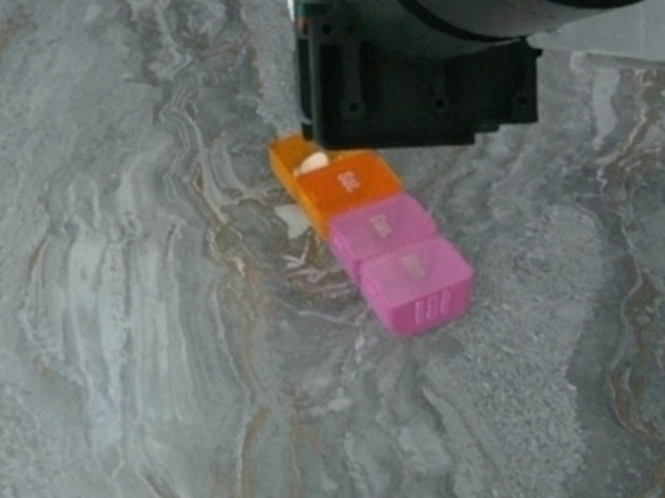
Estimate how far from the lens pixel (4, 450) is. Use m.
Roughly 0.419 m
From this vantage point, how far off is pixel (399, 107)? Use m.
Roughly 0.298 m
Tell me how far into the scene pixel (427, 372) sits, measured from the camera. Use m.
Roughly 0.442 m
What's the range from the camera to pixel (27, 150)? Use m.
Roughly 0.541 m
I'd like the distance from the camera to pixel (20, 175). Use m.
Roughly 0.528 m
